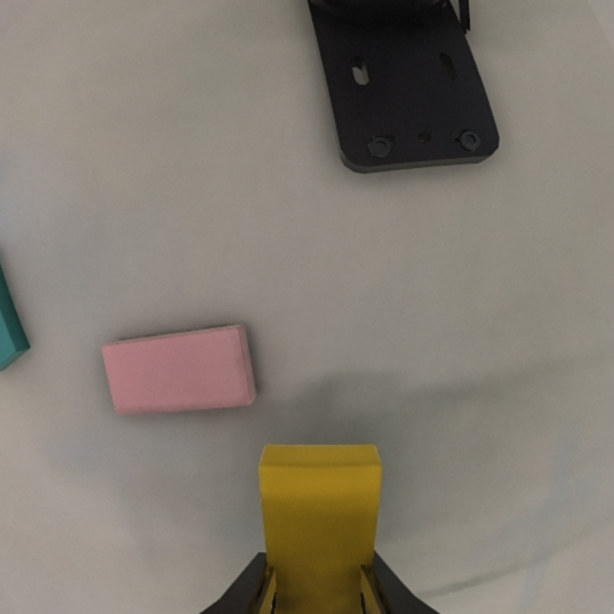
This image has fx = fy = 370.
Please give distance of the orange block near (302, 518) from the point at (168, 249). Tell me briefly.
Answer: Looks like 0.116m.
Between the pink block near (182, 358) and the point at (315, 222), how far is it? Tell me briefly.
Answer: Just about 0.075m.
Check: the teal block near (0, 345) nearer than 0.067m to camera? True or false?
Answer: false
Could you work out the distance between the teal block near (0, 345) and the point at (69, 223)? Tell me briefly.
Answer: approx 0.073m
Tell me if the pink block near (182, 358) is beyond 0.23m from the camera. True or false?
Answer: false
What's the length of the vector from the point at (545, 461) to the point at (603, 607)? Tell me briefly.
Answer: About 0.212m, straight-line.
